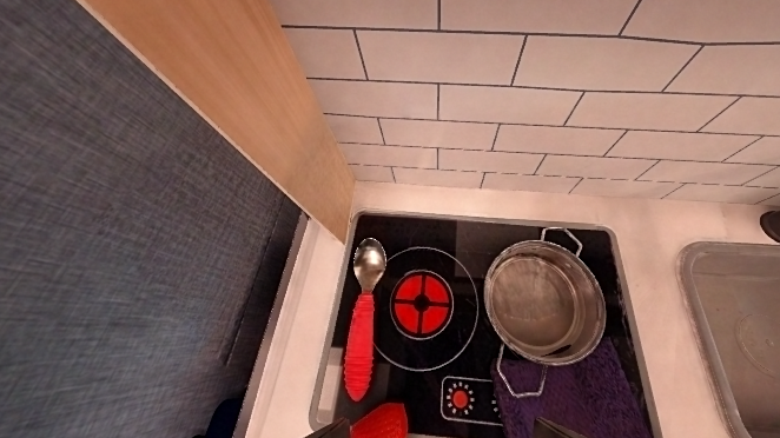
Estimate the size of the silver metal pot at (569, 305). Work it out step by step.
True size ≈ 9.7 cm
Opposite edges: (496, 331), (599, 287)
Apparent size = √((599 - 496)² + (331 - 287)²) = 112 px
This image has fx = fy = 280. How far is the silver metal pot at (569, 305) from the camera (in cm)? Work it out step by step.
Depth = focal length · true size / apparent size = 280 · 9.7 / 112 = 24.2 cm
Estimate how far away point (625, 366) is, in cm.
23.8
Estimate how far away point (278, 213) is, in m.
0.388
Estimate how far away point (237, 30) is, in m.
0.132
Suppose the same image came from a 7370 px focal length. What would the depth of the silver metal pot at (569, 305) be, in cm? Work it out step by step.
Depth = focal length · true size / apparent size = 7370 · 9.7 / 112 = 638.3 cm
